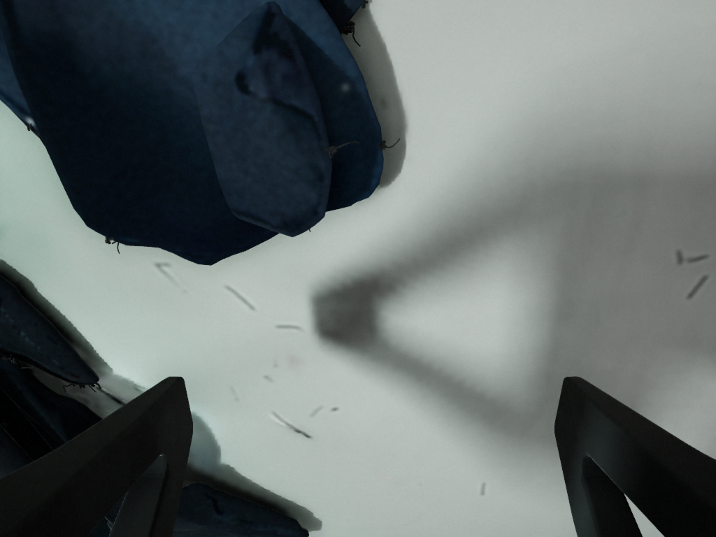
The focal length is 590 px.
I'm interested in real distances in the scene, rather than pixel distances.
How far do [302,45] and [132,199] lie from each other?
42mm

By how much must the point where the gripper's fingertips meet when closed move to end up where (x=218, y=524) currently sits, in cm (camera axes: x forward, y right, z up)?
(6.0, -4.4, -5.0)

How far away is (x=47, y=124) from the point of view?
0.320 ft

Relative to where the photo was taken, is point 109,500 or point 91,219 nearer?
point 109,500

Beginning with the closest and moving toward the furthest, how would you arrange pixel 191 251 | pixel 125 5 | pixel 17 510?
pixel 17 510 → pixel 125 5 → pixel 191 251

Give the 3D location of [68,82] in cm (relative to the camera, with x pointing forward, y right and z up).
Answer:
(9.4, -4.6, 3.0)

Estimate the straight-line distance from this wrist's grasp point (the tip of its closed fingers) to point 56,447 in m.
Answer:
0.09

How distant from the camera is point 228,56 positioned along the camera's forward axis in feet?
0.32

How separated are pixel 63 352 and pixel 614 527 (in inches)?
5.03

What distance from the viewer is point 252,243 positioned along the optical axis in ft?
0.40

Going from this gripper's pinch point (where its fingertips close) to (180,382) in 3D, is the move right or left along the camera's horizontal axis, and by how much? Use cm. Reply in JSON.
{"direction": "left", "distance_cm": 3.6}

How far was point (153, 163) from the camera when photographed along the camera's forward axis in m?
0.11

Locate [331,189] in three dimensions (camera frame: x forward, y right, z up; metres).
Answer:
(0.116, -0.005, 0.015)

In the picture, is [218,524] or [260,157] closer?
[260,157]

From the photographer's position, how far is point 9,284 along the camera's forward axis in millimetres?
138

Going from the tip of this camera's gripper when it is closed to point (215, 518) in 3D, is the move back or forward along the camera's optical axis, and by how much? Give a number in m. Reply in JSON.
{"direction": "forward", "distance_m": 0.058}

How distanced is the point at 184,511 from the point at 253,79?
0.417ft

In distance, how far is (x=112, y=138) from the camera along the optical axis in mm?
101

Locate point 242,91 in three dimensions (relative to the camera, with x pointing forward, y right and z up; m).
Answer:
(0.099, -0.019, 0.030)

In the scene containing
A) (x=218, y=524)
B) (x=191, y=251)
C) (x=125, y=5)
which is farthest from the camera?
(x=218, y=524)

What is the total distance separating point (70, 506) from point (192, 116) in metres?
0.06

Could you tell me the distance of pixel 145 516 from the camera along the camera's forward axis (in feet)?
0.33

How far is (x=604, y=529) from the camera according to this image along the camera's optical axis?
3.82 inches

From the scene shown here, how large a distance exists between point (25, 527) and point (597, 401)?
0.08 meters

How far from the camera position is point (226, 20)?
95 millimetres

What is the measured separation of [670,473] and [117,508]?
0.14 metres

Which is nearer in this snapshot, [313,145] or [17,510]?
[17,510]
